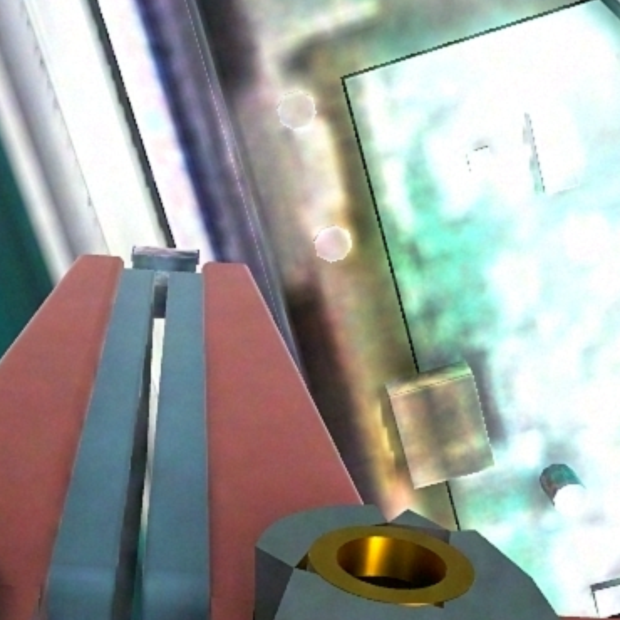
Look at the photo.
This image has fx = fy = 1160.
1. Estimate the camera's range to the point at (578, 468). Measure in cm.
around 17.7 centimeters
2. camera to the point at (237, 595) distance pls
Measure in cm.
around 4.8 centimeters
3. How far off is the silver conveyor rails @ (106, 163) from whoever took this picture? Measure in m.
around 0.151 meters
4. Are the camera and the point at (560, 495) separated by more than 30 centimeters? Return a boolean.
false
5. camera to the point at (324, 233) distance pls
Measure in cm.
around 16.4 centimeters
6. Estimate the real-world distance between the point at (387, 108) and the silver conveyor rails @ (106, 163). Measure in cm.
around 3.8 centimeters
